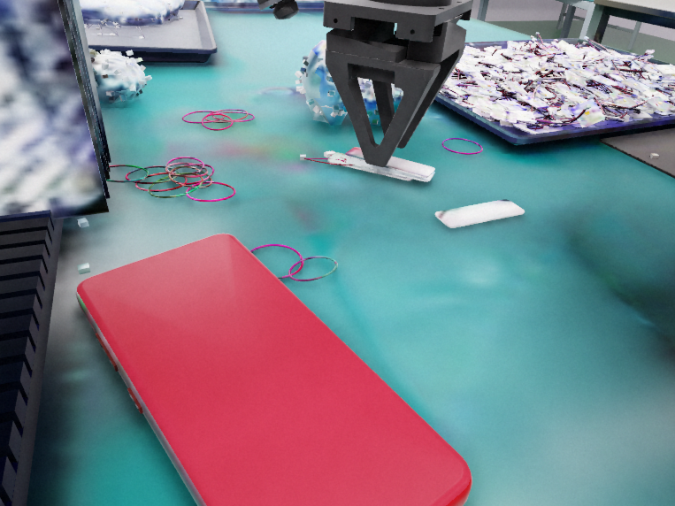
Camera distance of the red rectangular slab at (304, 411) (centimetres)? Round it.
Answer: about 17 centimetres
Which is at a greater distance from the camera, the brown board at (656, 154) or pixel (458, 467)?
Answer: the brown board at (656, 154)
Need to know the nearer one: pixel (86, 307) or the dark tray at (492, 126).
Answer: pixel (86, 307)
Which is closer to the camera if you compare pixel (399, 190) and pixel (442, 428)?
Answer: pixel (442, 428)
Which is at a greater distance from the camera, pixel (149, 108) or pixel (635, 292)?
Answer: pixel (149, 108)
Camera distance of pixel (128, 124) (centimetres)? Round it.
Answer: about 42 centimetres
